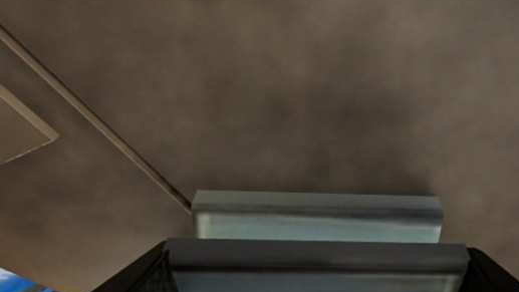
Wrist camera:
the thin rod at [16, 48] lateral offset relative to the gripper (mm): 61 left
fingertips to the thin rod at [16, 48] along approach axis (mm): 18
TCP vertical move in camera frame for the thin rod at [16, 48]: up
